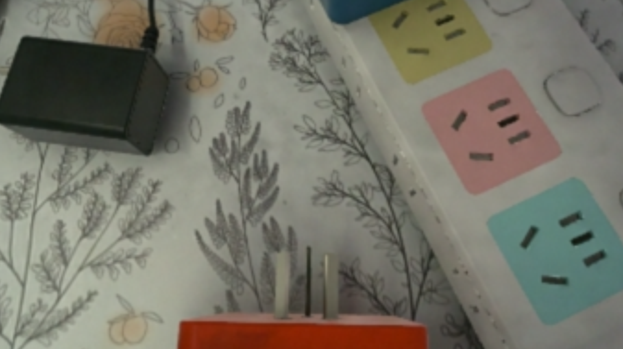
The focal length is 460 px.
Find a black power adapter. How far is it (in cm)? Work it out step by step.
Pixel: (37, 80)
Endpoints: (67, 145), (81, 42)
Apparent size = √((81 − 67)² + (145 − 42)²) = 104 px
True size ≈ 3.9 cm
Depth = focal length × true size ÷ apparent size = 460 × 3.9 ÷ 104 = 17.2 cm
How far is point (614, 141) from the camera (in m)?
0.148
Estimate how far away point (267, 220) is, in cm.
17.4
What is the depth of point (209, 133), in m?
0.185
